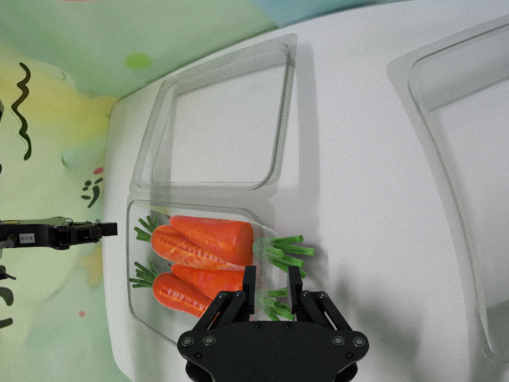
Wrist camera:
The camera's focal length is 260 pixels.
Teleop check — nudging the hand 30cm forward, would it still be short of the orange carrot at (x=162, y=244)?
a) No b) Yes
a) No
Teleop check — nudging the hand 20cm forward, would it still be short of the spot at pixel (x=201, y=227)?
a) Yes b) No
b) No
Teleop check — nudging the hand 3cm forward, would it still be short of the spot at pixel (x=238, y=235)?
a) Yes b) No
a) Yes
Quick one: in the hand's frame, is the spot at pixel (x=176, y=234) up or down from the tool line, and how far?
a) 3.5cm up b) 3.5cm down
b) 3.5cm down
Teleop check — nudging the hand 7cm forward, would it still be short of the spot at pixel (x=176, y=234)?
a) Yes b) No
a) Yes
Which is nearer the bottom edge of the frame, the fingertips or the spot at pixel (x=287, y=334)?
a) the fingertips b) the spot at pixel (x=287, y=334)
b) the spot at pixel (x=287, y=334)
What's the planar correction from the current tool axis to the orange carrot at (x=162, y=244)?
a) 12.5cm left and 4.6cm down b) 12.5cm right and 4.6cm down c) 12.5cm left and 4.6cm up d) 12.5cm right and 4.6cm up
a) 12.5cm left and 4.6cm down
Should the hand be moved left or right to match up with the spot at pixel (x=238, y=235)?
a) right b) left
b) left
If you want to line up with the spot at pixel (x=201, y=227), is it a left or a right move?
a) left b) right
a) left
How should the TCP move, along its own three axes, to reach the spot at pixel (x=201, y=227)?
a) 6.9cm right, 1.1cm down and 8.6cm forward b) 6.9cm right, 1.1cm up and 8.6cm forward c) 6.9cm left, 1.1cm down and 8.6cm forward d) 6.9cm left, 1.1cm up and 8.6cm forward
c) 6.9cm left, 1.1cm down and 8.6cm forward
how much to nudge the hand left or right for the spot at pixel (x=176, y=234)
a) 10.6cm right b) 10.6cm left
b) 10.6cm left
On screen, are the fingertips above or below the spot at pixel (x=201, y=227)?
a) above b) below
b) below
